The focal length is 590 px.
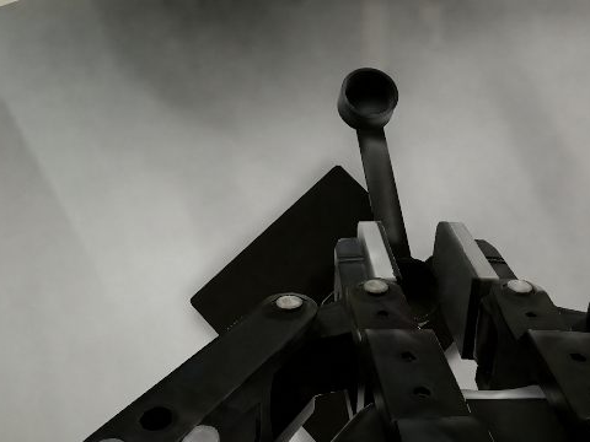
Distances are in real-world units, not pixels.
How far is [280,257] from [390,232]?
0.182ft

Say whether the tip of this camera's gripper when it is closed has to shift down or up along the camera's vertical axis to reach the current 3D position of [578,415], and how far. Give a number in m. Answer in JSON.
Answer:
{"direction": "down", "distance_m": 0.018}

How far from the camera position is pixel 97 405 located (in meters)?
0.21

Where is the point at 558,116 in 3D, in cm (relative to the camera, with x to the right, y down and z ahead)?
(10.6, -4.2, 23.6)

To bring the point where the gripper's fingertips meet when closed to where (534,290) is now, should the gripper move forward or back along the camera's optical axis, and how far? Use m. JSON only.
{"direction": "back", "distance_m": 0.045}

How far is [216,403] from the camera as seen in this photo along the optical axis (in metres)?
0.09

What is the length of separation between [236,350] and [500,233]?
0.15 m

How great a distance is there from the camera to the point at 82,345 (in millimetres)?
217

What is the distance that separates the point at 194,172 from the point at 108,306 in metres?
0.06

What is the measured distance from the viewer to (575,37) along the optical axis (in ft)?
0.80

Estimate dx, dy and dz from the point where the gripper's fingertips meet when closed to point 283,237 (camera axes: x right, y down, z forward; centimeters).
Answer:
(-3.7, -0.4, 5.0)

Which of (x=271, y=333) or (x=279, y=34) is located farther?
(x=279, y=34)

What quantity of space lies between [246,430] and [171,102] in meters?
0.17

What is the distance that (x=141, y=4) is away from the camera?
250 millimetres

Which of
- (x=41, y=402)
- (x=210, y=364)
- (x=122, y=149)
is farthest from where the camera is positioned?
(x=122, y=149)

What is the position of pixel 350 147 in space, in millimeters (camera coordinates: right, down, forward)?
(22, -29, 234)

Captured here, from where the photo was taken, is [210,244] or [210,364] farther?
[210,244]

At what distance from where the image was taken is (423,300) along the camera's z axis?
0.17 meters

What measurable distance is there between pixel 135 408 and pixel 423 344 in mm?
48

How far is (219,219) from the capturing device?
22.8cm

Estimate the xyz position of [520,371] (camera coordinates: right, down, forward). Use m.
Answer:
(0.041, 0.027, 0.106)

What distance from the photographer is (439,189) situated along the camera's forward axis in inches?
9.04

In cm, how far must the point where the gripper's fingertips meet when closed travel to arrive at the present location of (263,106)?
9.8

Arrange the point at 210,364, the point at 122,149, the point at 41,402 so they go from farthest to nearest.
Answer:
the point at 122,149 → the point at 41,402 → the point at 210,364

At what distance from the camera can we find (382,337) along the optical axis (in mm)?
102

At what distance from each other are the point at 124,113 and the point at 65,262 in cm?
6.3

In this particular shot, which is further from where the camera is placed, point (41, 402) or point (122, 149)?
point (122, 149)
